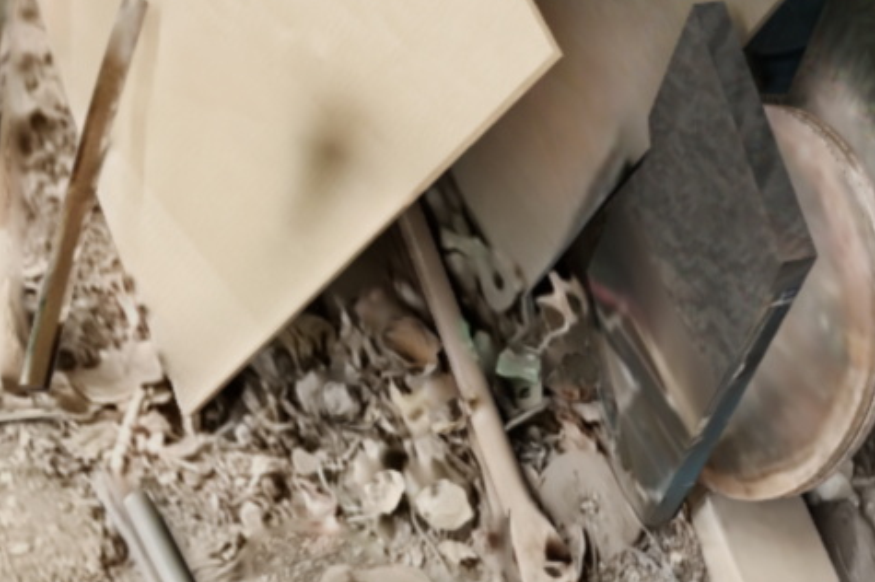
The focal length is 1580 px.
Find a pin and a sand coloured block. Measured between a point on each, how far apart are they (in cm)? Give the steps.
Pin: pixel (155, 525), depth: about 154.2 cm
Sand coloured block: pixel (778, 573), depth: about 164.5 cm
Gap across the image: about 62.8 cm
Depth gap = 164.5 - 154.2 = 10.3 cm
Straight-line distance = sqrt(gap across the image^2 + depth gap^2) = sqrt(62.8^2 + 10.3^2) = 63.6 cm
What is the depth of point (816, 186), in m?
1.54
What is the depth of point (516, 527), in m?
1.60
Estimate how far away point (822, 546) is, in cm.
169.0
